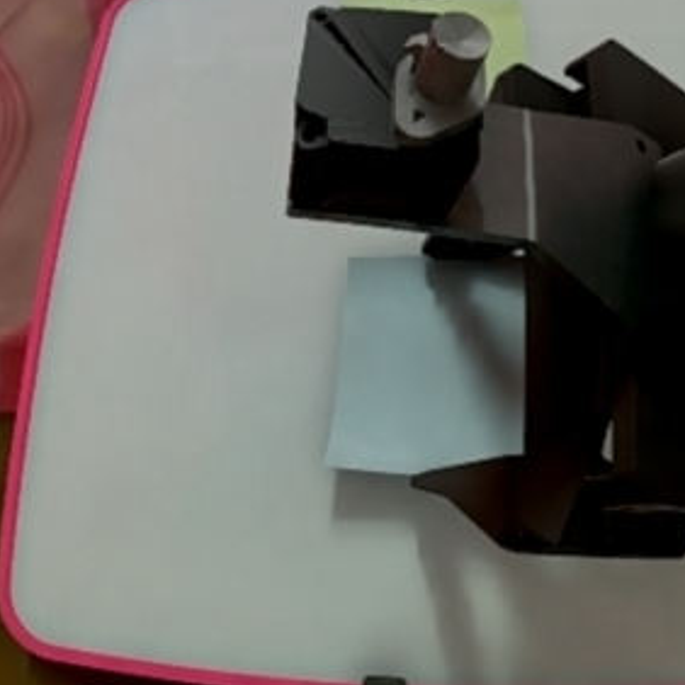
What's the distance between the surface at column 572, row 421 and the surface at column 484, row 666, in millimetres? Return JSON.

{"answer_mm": 111}

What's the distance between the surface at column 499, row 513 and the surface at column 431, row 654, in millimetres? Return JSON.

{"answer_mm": 92}

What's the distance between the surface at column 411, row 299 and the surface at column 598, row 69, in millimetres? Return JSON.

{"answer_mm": 110}

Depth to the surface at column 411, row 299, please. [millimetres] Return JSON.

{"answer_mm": 244}

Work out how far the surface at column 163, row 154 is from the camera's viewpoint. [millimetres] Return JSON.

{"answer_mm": 286}

